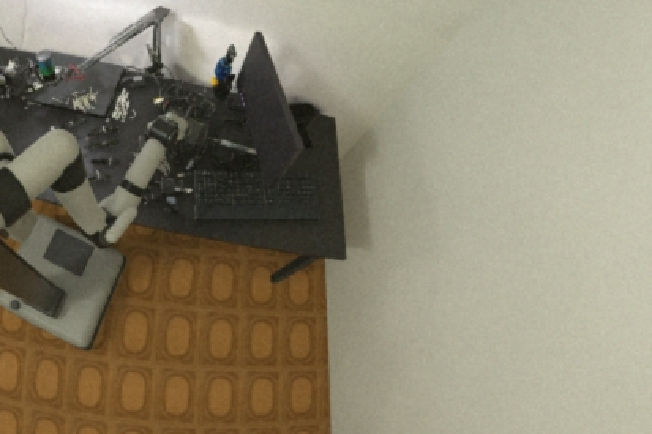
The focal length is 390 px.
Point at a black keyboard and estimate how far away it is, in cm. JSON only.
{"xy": [213, 198], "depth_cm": 127.8}
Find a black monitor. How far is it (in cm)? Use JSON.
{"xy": [273, 139], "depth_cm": 114.8}
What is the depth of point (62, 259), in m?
1.458
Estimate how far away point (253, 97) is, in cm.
125.1
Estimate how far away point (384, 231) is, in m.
1.613
